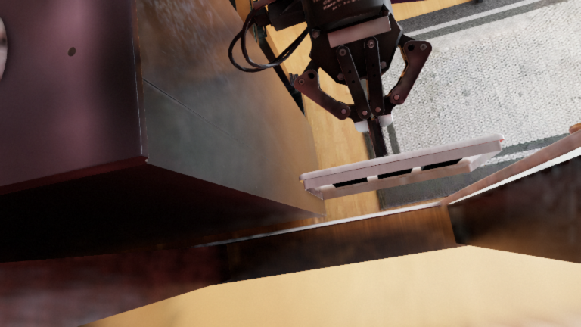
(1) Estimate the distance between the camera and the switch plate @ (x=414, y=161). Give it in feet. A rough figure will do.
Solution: around 1 ft
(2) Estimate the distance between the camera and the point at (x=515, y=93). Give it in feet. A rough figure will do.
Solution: around 5 ft
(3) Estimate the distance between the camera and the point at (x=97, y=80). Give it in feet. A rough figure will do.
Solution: around 1 ft
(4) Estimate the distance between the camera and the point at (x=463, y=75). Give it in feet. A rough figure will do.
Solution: around 5 ft
